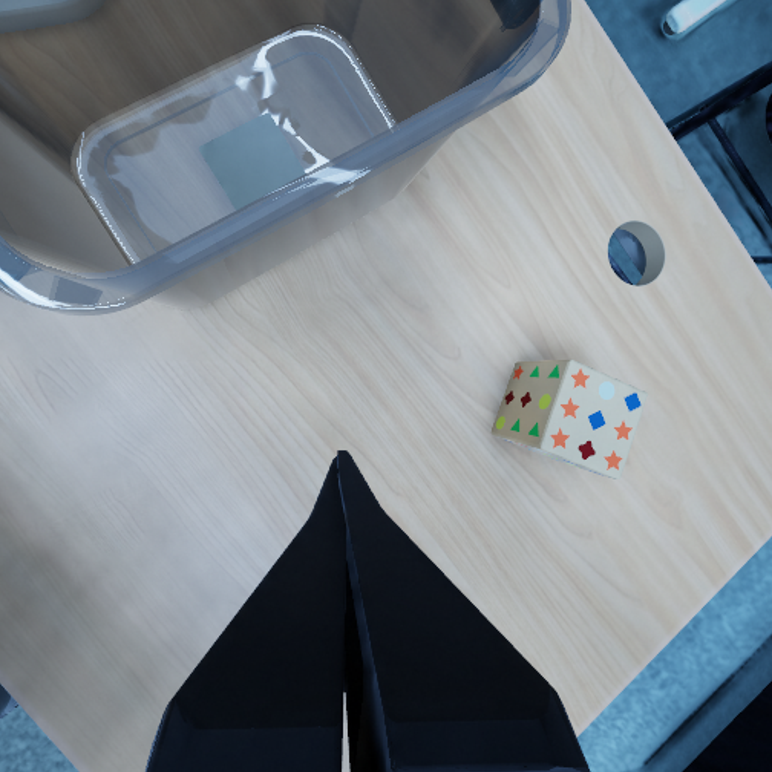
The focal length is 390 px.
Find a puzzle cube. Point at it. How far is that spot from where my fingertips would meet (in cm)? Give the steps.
Where the fingertips would meet: at (340, 473), depth ≈ 11.6 cm
Puzzle cube: at (553, 425), depth ≈ 22.6 cm
Ahead = object depth − fingertip depth = 22.6 − 11.6 = 11.0 cm
Right of the fingertips ≈ 12.3 cm
Down from the fingertips ≈ 0.4 cm
Distance = √(ahead² + right² + down²) = √(11.0² + 12.3² + 0.4²) = 16.5 cm
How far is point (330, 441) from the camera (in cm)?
26.3
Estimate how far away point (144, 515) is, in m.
0.245
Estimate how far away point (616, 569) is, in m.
0.292
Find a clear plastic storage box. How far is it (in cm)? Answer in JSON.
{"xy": [75, 31], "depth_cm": 19.1}
